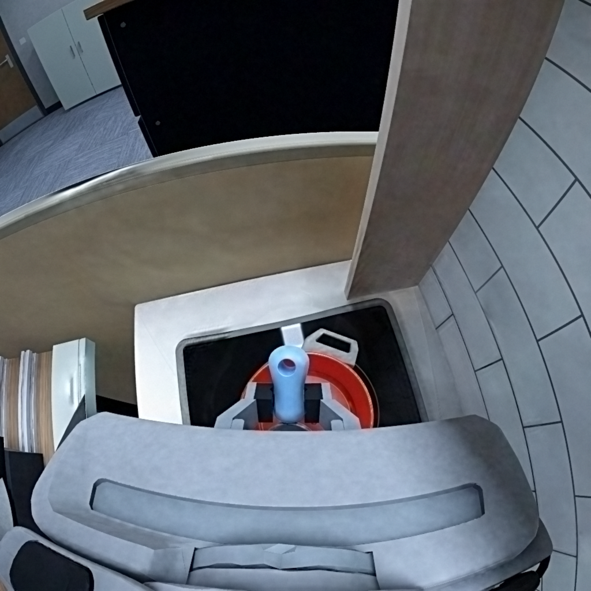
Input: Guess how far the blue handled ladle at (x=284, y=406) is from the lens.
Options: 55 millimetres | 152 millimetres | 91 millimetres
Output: 152 millimetres
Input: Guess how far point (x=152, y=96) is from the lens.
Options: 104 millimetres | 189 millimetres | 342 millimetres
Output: 342 millimetres
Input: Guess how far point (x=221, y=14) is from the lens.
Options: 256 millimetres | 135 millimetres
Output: 256 millimetres
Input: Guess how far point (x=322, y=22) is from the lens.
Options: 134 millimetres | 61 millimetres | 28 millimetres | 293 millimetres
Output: 293 millimetres
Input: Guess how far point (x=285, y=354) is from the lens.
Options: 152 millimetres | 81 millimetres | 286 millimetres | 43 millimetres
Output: 152 millimetres
